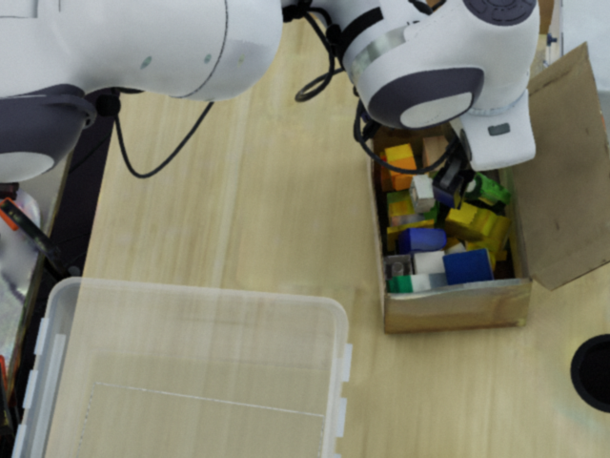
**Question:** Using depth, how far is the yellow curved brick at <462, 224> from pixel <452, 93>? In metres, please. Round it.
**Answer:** Roughly 0.3 m.

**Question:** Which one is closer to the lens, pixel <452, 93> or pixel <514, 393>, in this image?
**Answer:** Pixel <452, 93>.

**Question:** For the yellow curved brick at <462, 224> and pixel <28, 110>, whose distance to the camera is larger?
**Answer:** The yellow curved brick at <462, 224>.

